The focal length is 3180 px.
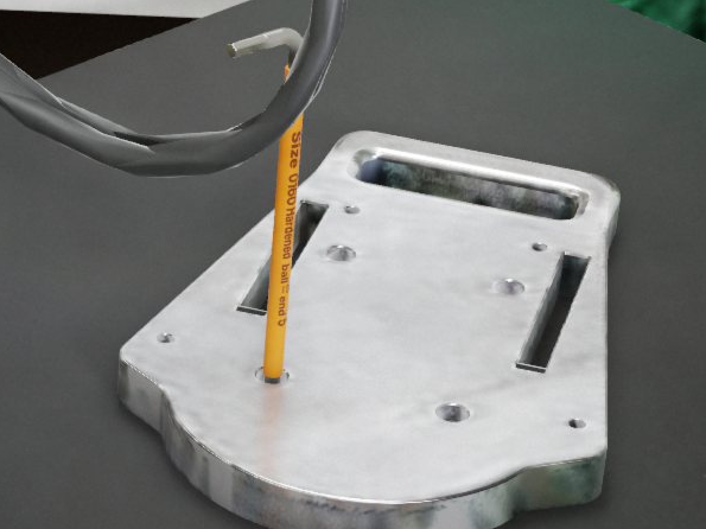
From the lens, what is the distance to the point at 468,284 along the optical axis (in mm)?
1275

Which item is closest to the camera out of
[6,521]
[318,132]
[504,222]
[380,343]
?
[6,521]

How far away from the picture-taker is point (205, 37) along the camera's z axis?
1.498 metres

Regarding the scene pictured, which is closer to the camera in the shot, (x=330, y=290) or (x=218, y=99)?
(x=330, y=290)

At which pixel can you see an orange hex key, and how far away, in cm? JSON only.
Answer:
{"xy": [288, 210], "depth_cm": 116.5}

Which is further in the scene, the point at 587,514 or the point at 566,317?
the point at 566,317

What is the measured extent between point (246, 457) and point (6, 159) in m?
0.276

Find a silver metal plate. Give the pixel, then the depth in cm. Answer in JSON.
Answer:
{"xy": [399, 444], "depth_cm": 116.9}

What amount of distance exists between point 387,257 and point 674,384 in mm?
127

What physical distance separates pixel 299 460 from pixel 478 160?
0.834ft

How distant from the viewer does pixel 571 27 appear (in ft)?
5.051

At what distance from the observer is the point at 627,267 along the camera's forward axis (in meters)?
1.339

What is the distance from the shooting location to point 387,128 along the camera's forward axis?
1432mm

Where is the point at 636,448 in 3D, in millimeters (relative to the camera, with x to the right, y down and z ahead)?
(109, 71, 1217)

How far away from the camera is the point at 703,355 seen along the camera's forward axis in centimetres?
128.2

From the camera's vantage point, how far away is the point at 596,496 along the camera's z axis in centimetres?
118.4

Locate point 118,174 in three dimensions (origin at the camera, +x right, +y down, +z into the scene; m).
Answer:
(-0.102, -0.039, 1.374)

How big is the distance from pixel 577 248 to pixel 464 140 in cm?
13.6

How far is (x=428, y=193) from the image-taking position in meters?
1.372
